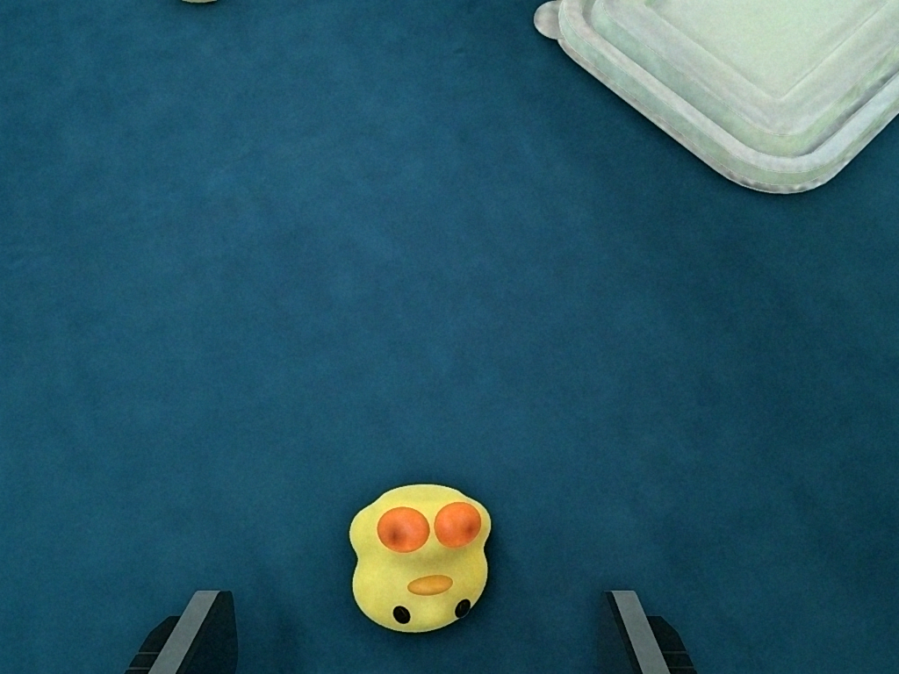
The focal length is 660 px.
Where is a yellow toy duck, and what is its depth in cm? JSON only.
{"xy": [427, 523], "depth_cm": 15.7}
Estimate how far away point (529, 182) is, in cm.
22.9
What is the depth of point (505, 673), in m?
0.173
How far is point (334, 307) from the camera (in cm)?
21.1
